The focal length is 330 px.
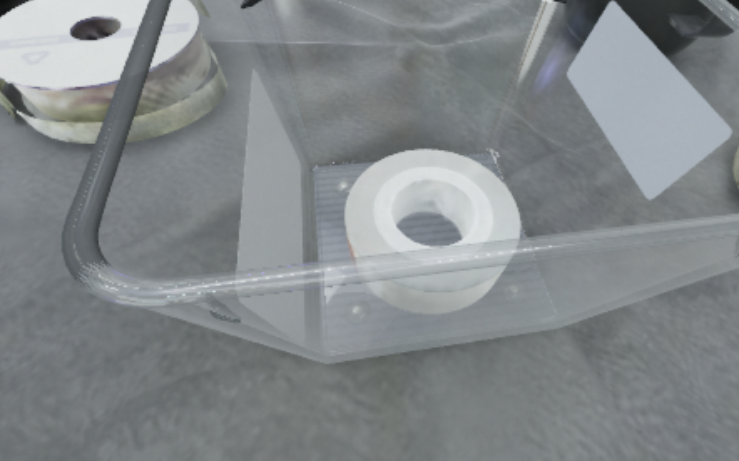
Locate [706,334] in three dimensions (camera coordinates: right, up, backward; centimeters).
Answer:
(11.6, -3.6, -9.6)

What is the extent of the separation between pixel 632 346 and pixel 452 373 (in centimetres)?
6.1

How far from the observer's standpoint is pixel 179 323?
0.359 ft

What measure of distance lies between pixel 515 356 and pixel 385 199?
0.064 metres

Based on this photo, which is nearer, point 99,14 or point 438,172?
point 438,172

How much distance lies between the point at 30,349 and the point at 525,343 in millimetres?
150

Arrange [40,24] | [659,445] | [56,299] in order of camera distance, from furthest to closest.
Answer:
[40,24], [56,299], [659,445]

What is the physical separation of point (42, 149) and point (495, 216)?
0.181 meters

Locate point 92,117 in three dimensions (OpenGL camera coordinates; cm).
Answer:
(-11.1, 4.4, -15.9)

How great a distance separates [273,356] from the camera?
0.101 meters

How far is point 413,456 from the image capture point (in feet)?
0.273

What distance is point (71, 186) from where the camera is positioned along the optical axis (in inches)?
5.69

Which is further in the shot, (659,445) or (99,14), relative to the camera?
(99,14)

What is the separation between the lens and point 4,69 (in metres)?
0.153

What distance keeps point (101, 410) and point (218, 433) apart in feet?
0.110

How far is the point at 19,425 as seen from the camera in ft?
0.313

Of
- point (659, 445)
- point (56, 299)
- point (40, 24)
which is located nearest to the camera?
point (659, 445)

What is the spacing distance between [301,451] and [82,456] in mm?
56

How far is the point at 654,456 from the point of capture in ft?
0.256

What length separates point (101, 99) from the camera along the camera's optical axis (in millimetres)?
154

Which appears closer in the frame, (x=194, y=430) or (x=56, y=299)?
(x=194, y=430)

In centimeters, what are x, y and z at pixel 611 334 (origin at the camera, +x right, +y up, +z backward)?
(8.1, -3.5, -9.7)

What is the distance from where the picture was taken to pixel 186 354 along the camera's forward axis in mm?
104
